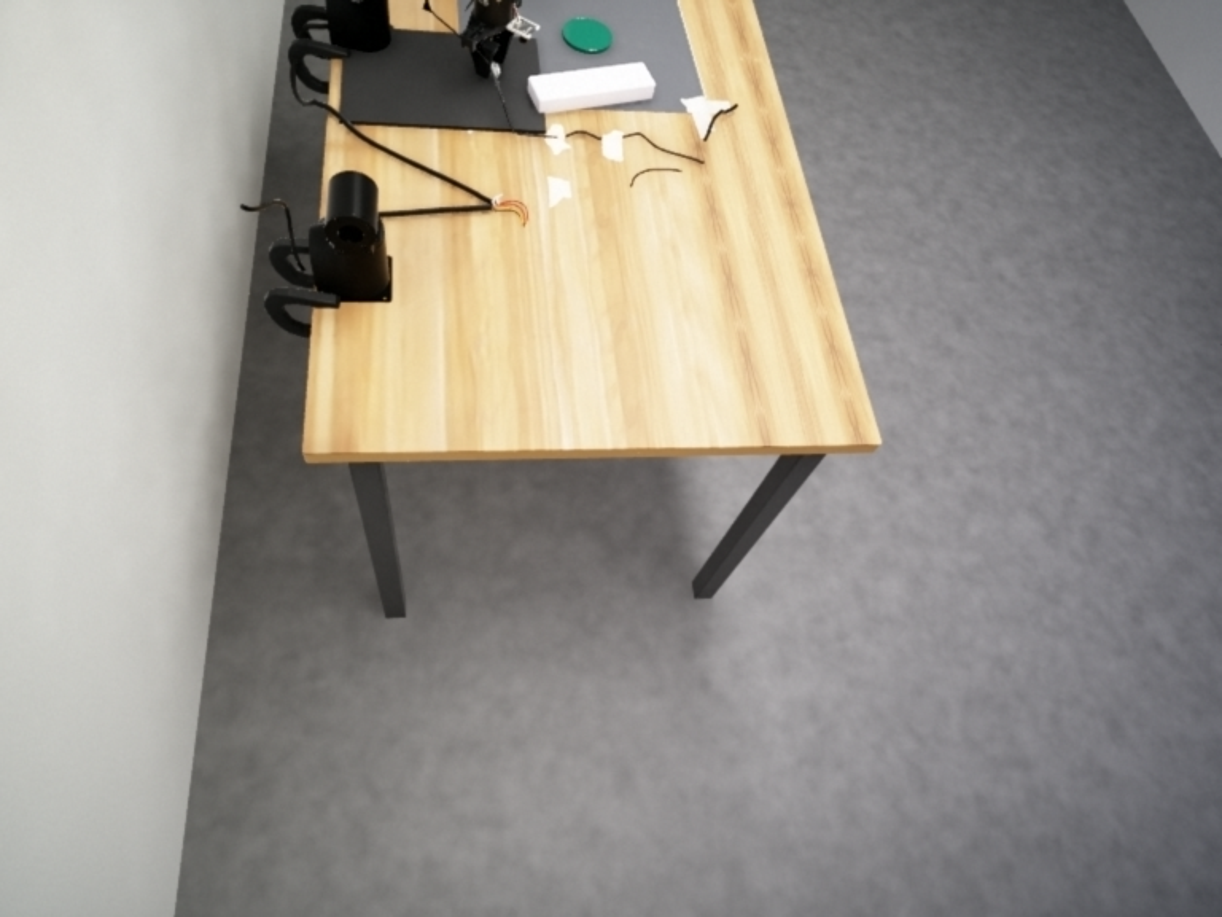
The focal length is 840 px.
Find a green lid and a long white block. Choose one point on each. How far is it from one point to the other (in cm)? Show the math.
Green lid: pixel (599, 37), depth ≈ 142.1 cm
Long white block: pixel (562, 99), depth ≈ 130.6 cm
Difference across the image ≈ 16.4 cm
Depth difference = 142.1 − 130.6 = 11.5 cm
Straight-line distance = √(difference across the image² + depth difference²) = √(16.4² + 11.5²) = 20.0 cm
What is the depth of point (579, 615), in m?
1.704
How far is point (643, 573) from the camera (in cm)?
177.0
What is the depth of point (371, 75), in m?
1.291
